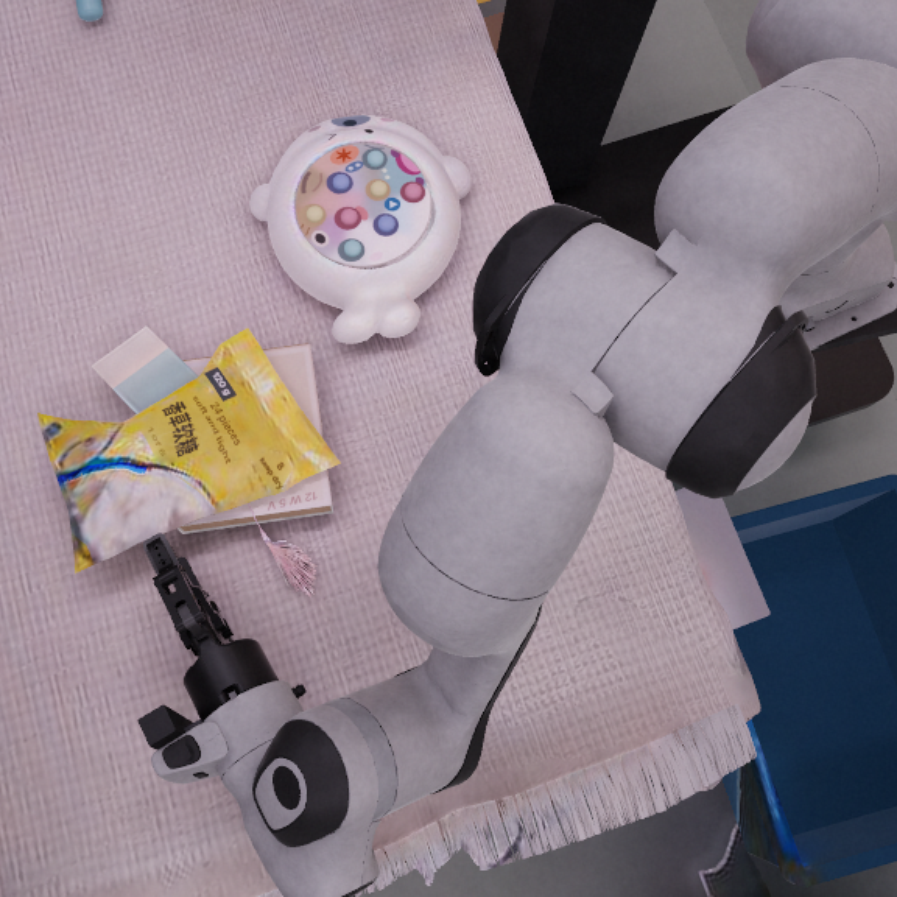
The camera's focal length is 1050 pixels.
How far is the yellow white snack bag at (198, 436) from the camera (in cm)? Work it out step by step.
Actual span ~ 24.0 cm
Edges: (62, 492), (293, 398)
Apparent span = sqrt((293 - 62)**2 + (492 - 398)**2) = 249 px
Depth = focal length * actual span / apparent span = 1050 * 24.0 / 249 = 101.2 cm
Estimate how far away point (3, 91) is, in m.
1.188
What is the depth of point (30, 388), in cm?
109.6
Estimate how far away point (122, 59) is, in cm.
119.5
